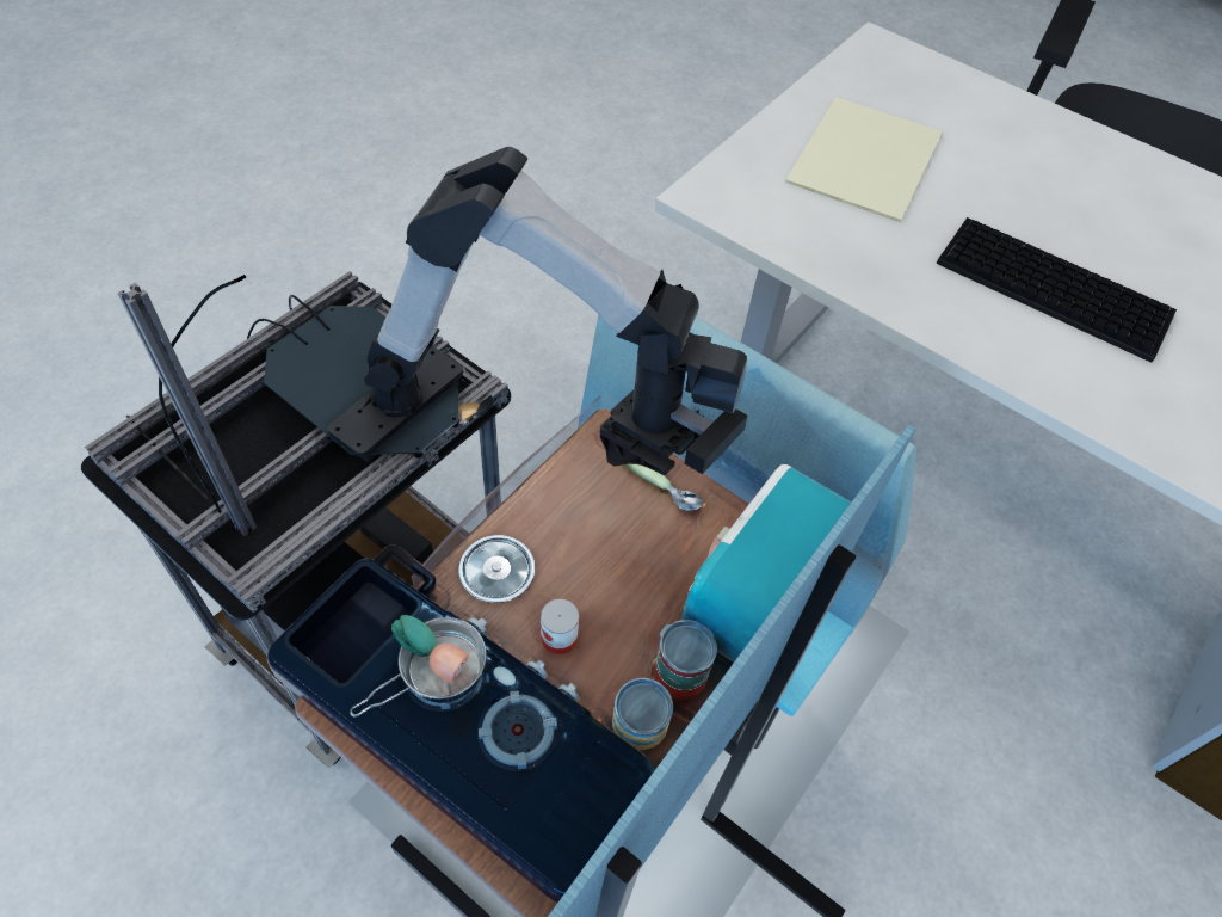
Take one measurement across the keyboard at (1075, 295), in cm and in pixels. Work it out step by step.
Physical span: about 35.7 cm
Edges: (951, 239), (1164, 336)
Span in the image = sqrt((1164 - 951)^2 + (336 - 239)^2) = 234 px
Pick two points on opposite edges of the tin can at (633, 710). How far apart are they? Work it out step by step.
Physical span: about 6.5 cm
Edges: (614, 704), (669, 722)
Span in the image = sqrt((669 - 614)^2 + (722 - 704)^2) = 58 px
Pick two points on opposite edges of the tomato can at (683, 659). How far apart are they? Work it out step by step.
Physical span: about 6.4 cm
Edges: (657, 655), (712, 664)
Span in the image = sqrt((712 - 657)^2 + (664 - 655)^2) = 56 px
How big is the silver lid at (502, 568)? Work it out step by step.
Physical span: about 9.9 cm
Edges: (458, 568), (535, 568)
Span in the image = 535 - 458 = 77 px
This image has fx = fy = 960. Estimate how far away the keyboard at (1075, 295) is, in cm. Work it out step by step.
Distance = focal length * physical span / span in the image = 960 * 35.7 / 234 = 146.5 cm
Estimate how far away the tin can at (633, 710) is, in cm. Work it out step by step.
Distance = focal length * physical span / span in the image = 960 * 6.5 / 58 = 107.6 cm
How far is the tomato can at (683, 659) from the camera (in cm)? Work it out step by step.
Distance = focal length * physical span / span in the image = 960 * 6.4 / 56 = 109.7 cm
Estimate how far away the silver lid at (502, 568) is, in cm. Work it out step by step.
Distance = focal length * physical span / span in the image = 960 * 9.9 / 77 = 123.4 cm
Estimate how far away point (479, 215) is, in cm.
94.0
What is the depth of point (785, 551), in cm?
110.2
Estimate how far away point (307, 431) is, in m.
1.365
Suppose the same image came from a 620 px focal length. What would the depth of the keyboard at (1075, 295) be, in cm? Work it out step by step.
Distance = focal length * physical span / span in the image = 620 * 35.7 / 234 = 94.6 cm
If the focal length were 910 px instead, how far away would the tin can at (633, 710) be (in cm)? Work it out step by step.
Distance = focal length * physical span / span in the image = 910 * 6.5 / 58 = 102.0 cm
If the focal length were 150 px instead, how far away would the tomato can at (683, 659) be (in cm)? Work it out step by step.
Distance = focal length * physical span / span in the image = 150 * 6.4 / 56 = 17.1 cm
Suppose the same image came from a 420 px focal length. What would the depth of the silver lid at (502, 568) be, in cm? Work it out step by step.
Distance = focal length * physical span / span in the image = 420 * 9.9 / 77 = 54.0 cm
